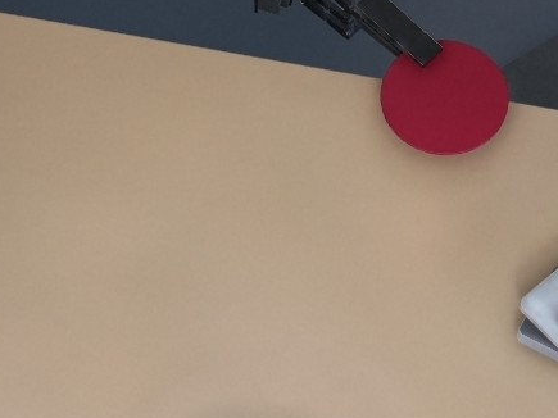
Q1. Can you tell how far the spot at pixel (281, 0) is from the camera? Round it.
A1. 7 ft.

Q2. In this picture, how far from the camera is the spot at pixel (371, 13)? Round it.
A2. 7 ft.

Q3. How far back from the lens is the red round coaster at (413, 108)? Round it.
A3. 7 ft.

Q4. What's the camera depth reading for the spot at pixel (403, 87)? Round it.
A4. 7 ft.

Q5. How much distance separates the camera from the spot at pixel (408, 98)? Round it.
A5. 7 ft.

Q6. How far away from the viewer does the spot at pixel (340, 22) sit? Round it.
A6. 7 ft.

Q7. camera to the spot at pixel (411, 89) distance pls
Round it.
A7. 7 ft.

